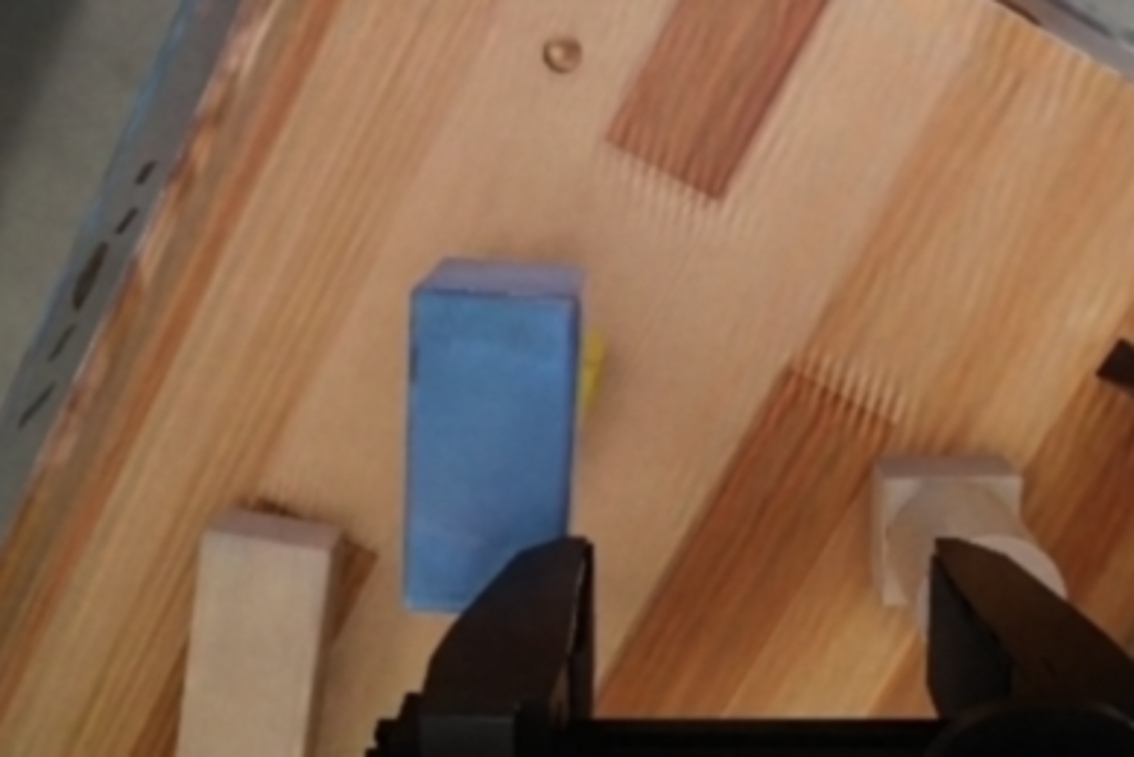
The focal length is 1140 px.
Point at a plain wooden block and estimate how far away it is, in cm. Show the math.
Position in the image: (279, 580)
Edge pixels: (190, 629), (329, 649)
Apparent span = √((329 − 190)² + (649 − 629)²) = 140 px
Actual span ≈ 3.1 cm
Distance from the camera = focal length × actual span ÷ apparent span = 1140 × 3.1 ÷ 140 = 25.2 cm
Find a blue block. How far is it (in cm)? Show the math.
Position in the image: (469, 480)
Edge pixels: (406, 433), (578, 439)
Apparent span = √((578 − 406)² + (439 − 433)²) = 172 px
Actual span ≈ 3.0 cm
Distance from the camera = focal length × actual span ÷ apparent span = 1140 × 3.0 ÷ 172 = 19.9 cm
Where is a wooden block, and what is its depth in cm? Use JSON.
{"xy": [989, 474], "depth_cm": 25.0}
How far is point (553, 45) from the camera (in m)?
0.244
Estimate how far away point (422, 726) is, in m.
0.125
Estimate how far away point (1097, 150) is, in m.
0.249
